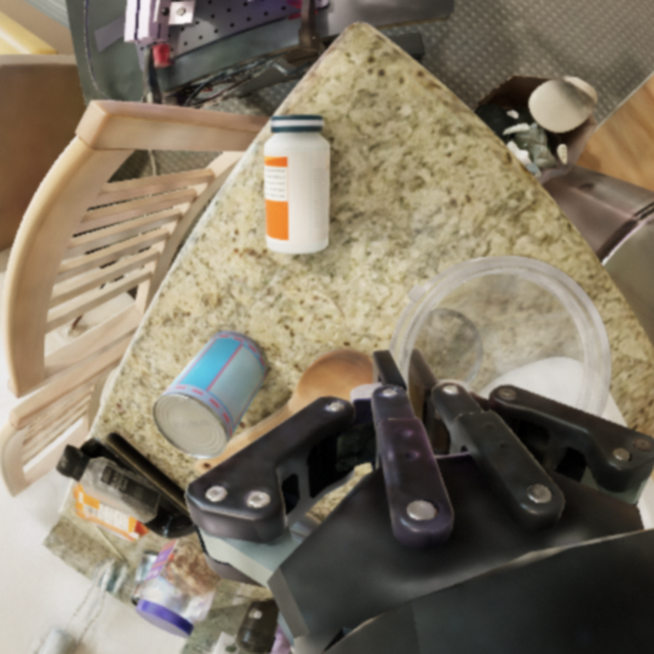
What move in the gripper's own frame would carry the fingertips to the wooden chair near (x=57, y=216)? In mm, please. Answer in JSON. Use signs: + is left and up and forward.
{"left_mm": 292, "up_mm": 74, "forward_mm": 193}

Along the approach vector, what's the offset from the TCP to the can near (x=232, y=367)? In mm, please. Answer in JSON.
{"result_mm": 174}

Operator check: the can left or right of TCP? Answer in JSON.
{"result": "left"}

